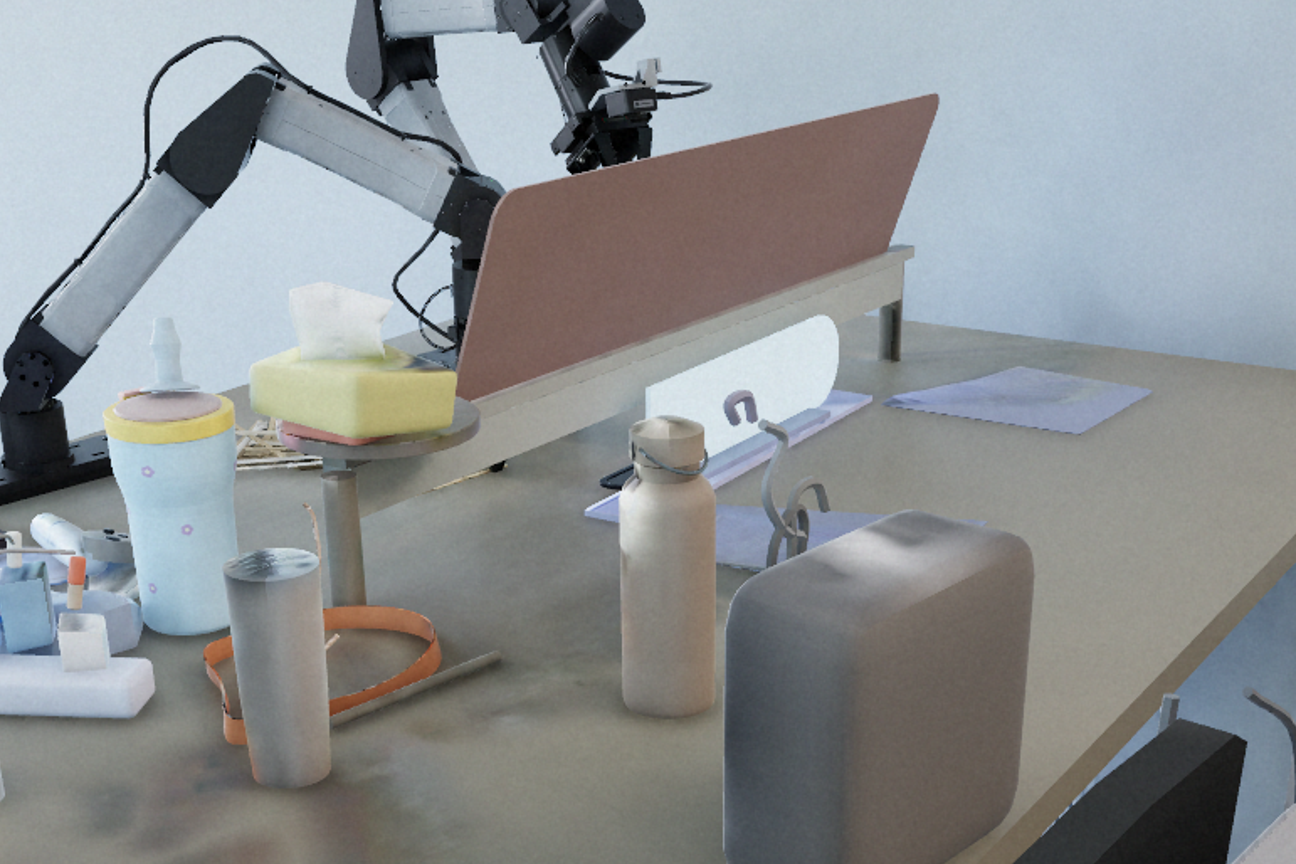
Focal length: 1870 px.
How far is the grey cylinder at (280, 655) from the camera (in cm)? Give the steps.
Real size: about 16.1 cm
Opposite edges: (268, 548), (295, 788)
Apparent size = sqrt((295 - 268)^2 + (788 - 548)^2) = 242 px
Distance from the camera = focal length * real size / apparent size = 1870 * 16.1 / 242 = 124.4 cm
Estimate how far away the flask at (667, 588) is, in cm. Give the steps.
Real size: about 21.8 cm
Opposite edges: (667, 415), (667, 719)
Apparent size = 719 - 415 = 304 px
Distance from the camera = focal length * real size / apparent size = 1870 * 21.8 / 304 = 134.1 cm
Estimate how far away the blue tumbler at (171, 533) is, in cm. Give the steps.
Real size: about 8.0 cm
Opposite edges: (131, 537), (235, 528)
Apparent size = sqrt((235 - 131)^2 + (537 - 528)^2) = 104 px
Distance from the camera = focal length * real size / apparent size = 1870 * 8.0 / 104 = 143.8 cm
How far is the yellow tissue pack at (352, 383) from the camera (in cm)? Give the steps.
Real size: about 11.1 cm
Opposite edges: (340, 434), (376, 295)
Apparent size = sqrt((376 - 340)^2 + (434 - 295)^2) = 144 px
Distance from the camera = focal length * real size / apparent size = 1870 * 11.1 / 144 = 144.1 cm
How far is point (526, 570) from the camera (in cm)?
162.7
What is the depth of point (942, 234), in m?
2.404
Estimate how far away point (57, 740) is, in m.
1.324
